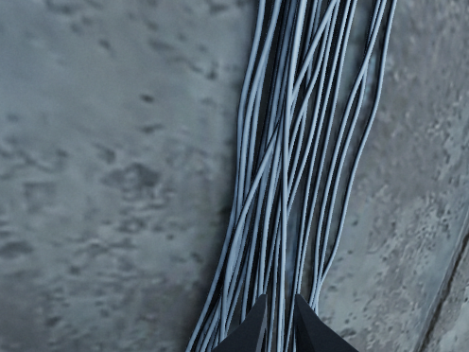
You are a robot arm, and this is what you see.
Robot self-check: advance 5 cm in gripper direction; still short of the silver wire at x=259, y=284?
No

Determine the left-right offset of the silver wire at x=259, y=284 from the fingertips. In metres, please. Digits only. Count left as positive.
+0.012

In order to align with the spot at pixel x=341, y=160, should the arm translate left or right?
right

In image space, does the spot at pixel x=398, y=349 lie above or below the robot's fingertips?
Below

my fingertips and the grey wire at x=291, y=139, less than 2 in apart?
No

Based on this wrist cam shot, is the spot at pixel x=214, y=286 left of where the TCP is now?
Yes

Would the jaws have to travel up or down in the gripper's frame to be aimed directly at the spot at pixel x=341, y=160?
up

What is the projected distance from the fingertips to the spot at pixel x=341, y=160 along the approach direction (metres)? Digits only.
0.065

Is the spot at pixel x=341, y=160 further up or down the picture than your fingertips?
Up

